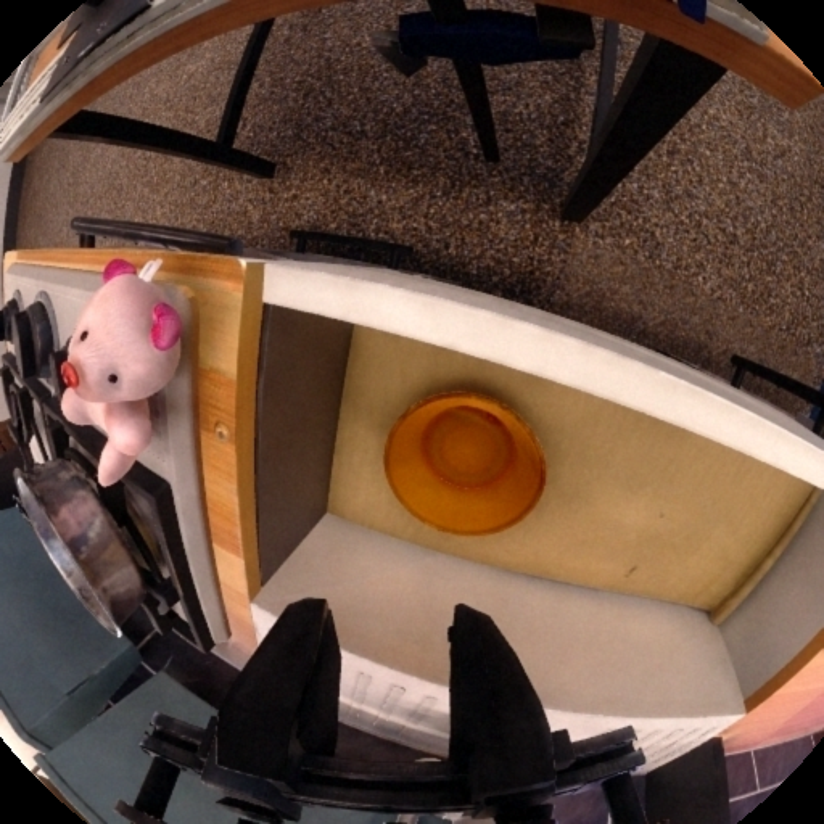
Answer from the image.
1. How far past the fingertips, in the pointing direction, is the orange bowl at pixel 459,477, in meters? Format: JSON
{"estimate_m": 0.120}
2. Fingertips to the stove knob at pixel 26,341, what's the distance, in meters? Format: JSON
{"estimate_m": 0.234}
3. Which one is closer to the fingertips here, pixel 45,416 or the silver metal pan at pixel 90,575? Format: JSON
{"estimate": "silver metal pan"}
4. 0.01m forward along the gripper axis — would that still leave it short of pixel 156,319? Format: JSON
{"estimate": true}
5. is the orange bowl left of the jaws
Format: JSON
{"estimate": false}
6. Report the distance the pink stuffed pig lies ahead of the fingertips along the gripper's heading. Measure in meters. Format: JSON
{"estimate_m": 0.017}
